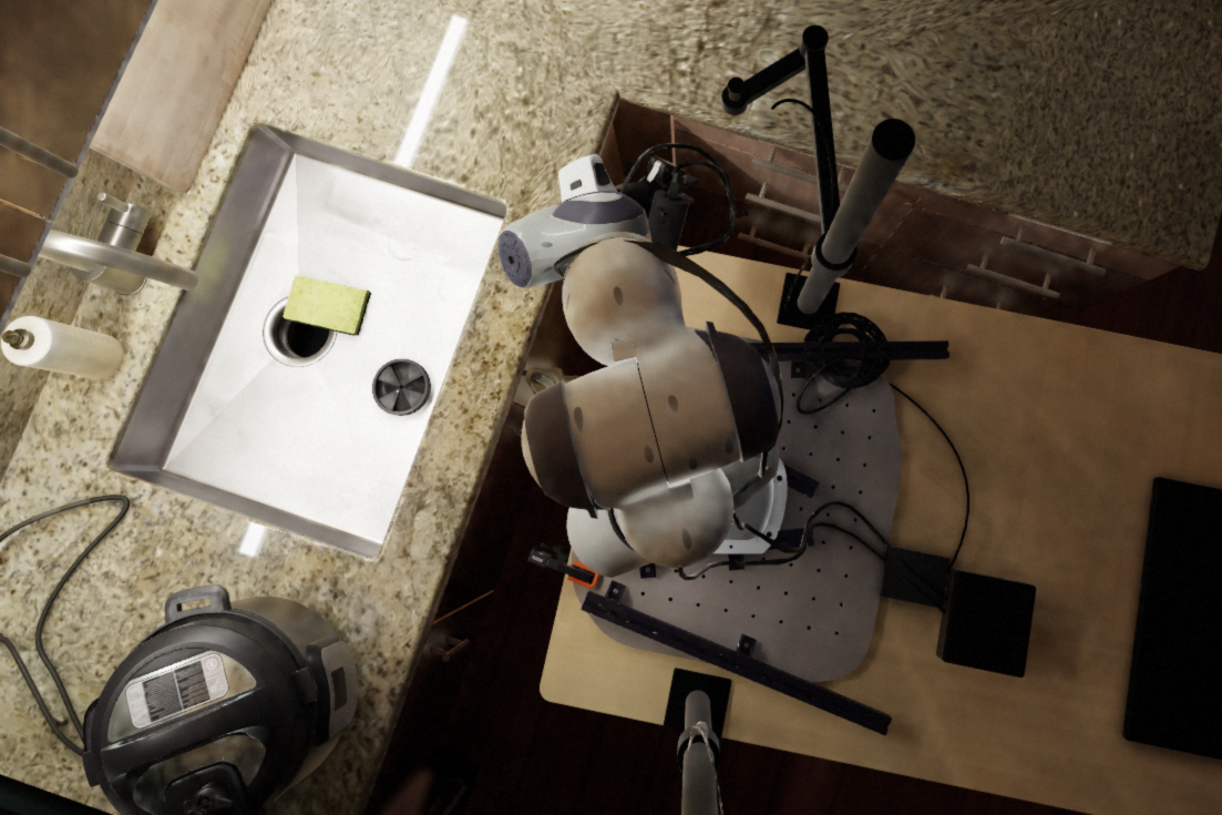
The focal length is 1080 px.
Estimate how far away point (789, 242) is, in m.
2.203
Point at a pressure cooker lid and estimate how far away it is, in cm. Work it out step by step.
Pixel: (202, 733)
Edges: (101, 694), (301, 753)
Size in the image = √((301 − 101)² + (753 − 694)²) = 209 px
True size ≈ 22.6 cm
Depth = focal length × true size ÷ size in the image = 1080 × 22.6 ÷ 209 = 116.8 cm
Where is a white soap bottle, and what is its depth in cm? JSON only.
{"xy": [91, 349], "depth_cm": 141.0}
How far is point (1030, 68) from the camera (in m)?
1.593
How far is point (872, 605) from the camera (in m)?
1.551
